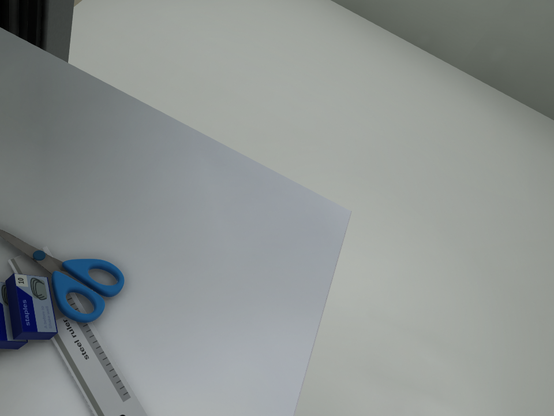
Prompt: If you measured from the camera, how much farther would the spot at pixel 76,288 be than the spot at pixel 4,341? (Unit: centimetres)
Response: 5.6 cm

Prompt: Depth estimate for the blue handled scissors near 58,288, please. (Unit: centimetres)
Response: 40.4 cm

Prompt: Please identify which of the spot at pixel 10,299 and the spot at pixel 97,259 is nearest the camera.
Response: The spot at pixel 10,299

Prompt: Depth comparison between the spot at pixel 26,337 and the spot at pixel 25,22: which is farther?
Response: The spot at pixel 25,22

Prompt: If I drew a straight line from the spot at pixel 118,408 to the blue handled scissors near 58,288, how long would it be? (Unit: centimetres)
Response: 11.0 cm

Prompt: Find the real distance, not the image one, between the spot at pixel 10,299 and the spot at pixel 26,337. (Unit: centimetres)
Response: 3.3 cm

Prompt: If I drew a straight line from the spot at pixel 25,22 to the spot at pixel 97,259, how long would it be? (Unit: centimetres)
Response: 58.9 cm

